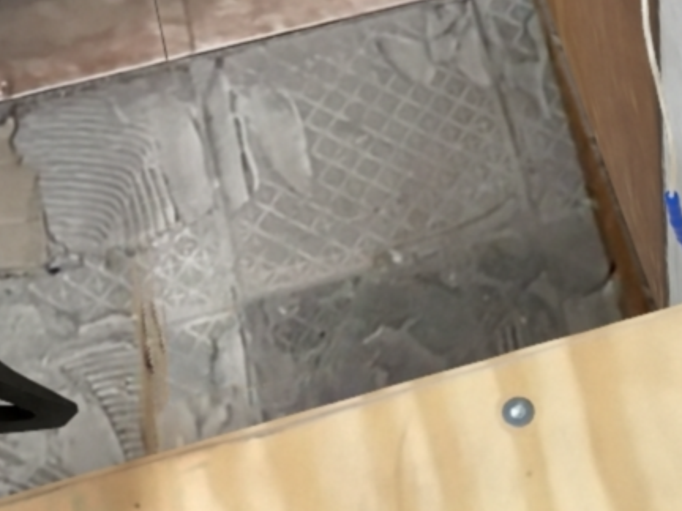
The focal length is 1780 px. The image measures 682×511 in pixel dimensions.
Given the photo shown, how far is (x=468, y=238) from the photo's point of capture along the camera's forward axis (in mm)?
2082

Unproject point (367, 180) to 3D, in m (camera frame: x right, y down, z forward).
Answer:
(0.032, -0.090, 2.142)

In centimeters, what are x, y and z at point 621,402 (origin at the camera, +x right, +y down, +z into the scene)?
(14.5, 7.7, 91.5)

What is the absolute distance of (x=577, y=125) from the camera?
2.124 m

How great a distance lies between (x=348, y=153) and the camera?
216.4 centimetres

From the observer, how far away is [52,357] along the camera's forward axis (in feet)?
6.925

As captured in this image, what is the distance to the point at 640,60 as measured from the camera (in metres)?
1.556

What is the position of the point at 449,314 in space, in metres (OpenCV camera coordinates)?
(0.124, 0.068, 2.042)

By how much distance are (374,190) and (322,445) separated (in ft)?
3.978

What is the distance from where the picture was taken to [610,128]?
76.08 inches

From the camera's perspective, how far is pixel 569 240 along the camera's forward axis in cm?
205.7

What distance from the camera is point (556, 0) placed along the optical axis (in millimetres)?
2088

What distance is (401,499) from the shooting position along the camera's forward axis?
914mm
